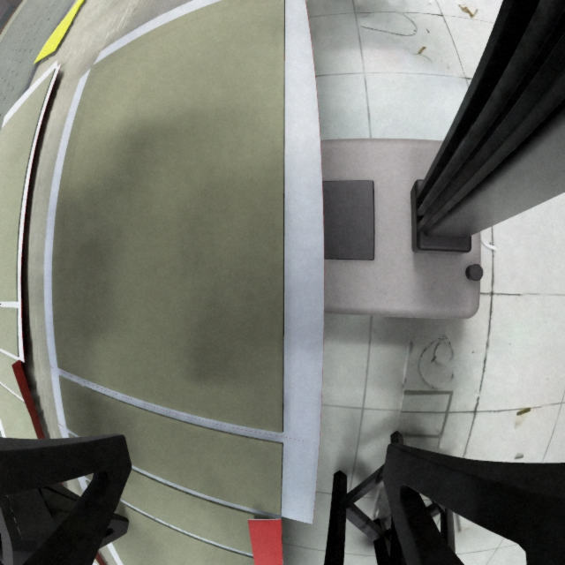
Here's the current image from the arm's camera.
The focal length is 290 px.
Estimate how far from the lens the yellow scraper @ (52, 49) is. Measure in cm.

About 18.3 cm.

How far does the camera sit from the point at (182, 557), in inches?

About 4.9 in.

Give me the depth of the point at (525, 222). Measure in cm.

About 70.3 cm.

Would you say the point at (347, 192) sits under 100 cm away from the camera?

Yes.

